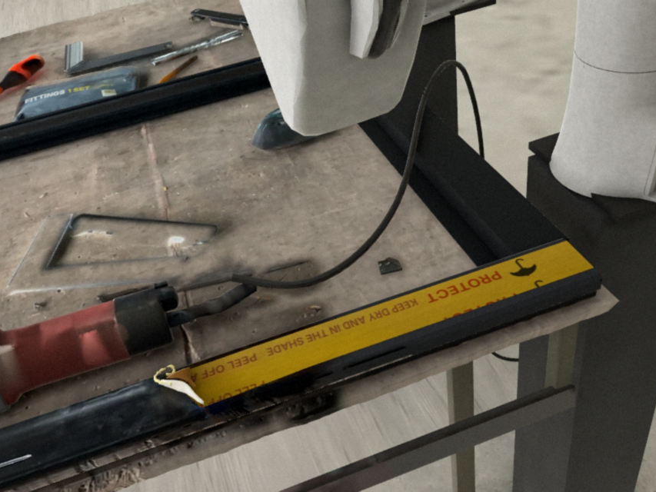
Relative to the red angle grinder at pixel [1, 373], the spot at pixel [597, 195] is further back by 133mm.
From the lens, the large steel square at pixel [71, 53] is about 1261mm away.
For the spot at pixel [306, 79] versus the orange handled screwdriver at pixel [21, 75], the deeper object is the orange handled screwdriver at pixel [21, 75].
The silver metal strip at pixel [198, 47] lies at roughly 1223mm from the camera.
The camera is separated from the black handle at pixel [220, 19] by 1285mm.
